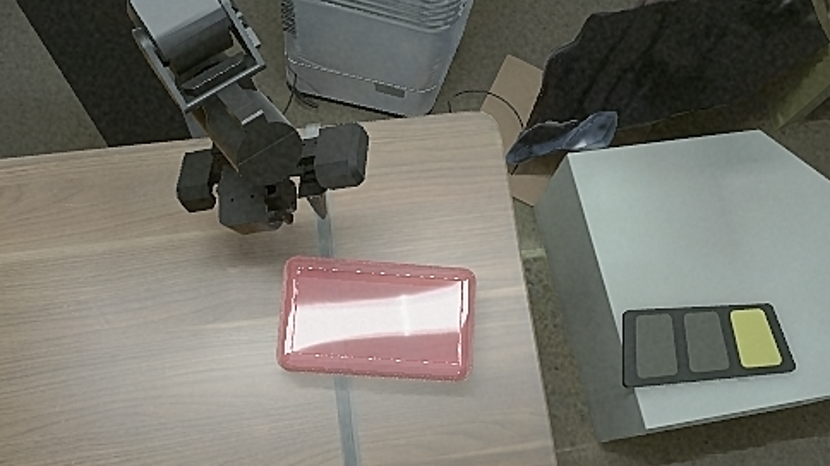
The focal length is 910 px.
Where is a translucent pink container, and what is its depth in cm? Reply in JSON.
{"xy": [408, 305], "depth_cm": 95.8}
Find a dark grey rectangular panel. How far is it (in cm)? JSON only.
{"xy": [757, 328], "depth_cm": 162.5}
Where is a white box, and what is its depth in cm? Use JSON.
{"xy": [614, 237], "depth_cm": 165.7}
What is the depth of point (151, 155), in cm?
102.5
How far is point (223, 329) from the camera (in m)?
0.991
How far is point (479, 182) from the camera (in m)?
1.056
